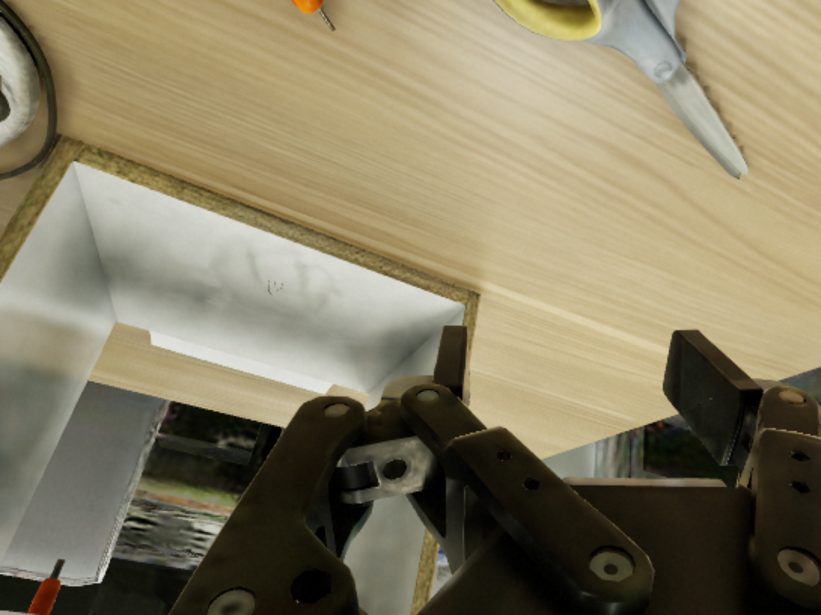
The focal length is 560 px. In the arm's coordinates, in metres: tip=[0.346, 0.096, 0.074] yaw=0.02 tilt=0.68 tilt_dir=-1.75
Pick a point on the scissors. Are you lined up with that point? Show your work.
Scissors: at (628, 26)
Spot straight below the gripper: (594, 22)
Gap right in the image ≈ 0.015 m
Gap up in the image ≈ 0.000 m
Image right, in the arm's axes = (cos(yaw), sin(yaw)) = (cos(0.02), sin(0.02)) = (1.000, 0.020)
Image up, in the arm's axes = (-sin(yaw), cos(yaw)) = (-0.020, 1.000)
Move = gap right × image right + gap up × image up = 0.015 × (1.000, 0.020) + 0.000 × (-0.020, 1.000) = (0.015, 0.000) m
Goal = tip + move = (0.346, 0.096) + (0.015, 0.000) = (0.361, 0.096) m
Length of the move = √(0.015² + 0.000²) = 0.015 m
Lined up (within 0.02 m)? 0.015 < 0.02, so yes
